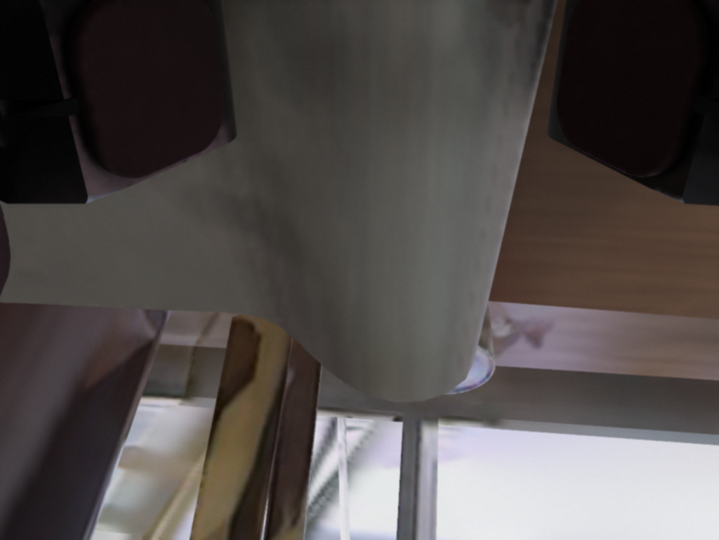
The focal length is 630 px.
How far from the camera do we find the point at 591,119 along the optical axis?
11.8 centimetres

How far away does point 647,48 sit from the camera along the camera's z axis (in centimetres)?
10.3

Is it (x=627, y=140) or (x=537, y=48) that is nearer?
(x=627, y=140)

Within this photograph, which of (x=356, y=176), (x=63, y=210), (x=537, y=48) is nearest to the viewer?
(x=537, y=48)

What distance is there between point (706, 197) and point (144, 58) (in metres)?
0.097

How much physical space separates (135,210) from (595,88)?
0.157 meters

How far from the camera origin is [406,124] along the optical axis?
135 millimetres

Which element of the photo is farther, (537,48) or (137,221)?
(137,221)

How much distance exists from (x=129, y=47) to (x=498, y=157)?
0.086 meters

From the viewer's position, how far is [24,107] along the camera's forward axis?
0.102 meters

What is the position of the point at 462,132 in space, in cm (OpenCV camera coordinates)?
(2.3, -3.0, 13.8)

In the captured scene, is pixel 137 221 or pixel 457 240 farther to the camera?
pixel 137 221

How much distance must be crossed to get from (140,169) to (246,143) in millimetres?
72

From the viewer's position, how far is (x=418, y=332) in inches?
7.83

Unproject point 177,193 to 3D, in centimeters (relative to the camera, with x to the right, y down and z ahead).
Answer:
(-6.1, -2.5, 20.9)

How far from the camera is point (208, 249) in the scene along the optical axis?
0.755 ft

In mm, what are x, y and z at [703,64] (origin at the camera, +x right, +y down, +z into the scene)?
(53, -31, 96)

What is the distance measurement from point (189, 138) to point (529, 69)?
7.3 centimetres

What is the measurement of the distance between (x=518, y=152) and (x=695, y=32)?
65 millimetres

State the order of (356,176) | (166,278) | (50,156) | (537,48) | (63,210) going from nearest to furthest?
(50,156), (537,48), (356,176), (63,210), (166,278)

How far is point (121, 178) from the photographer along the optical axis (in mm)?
111

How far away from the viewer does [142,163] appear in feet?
0.364

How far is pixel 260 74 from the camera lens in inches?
5.97
